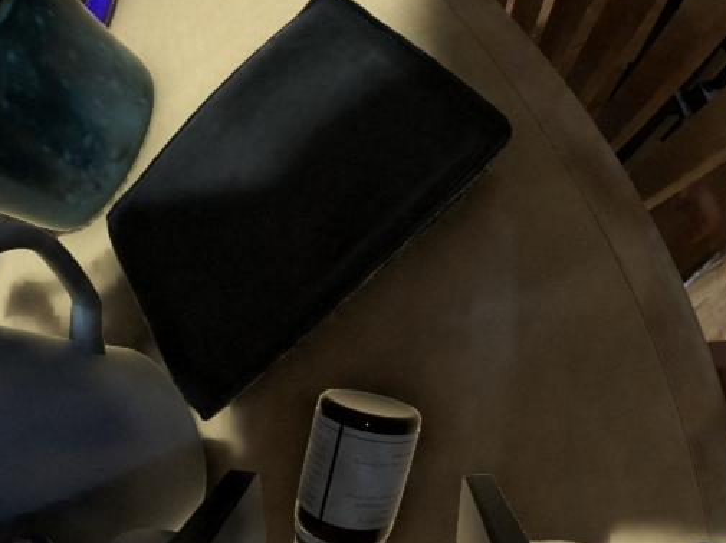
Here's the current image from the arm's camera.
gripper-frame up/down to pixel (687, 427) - 0.2 in up
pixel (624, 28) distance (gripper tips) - 9.5 in
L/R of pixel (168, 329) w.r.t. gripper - left
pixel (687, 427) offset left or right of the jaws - 3.9 in to the right
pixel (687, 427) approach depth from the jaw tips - 0.2 in
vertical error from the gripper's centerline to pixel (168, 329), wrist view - 1.6 in up
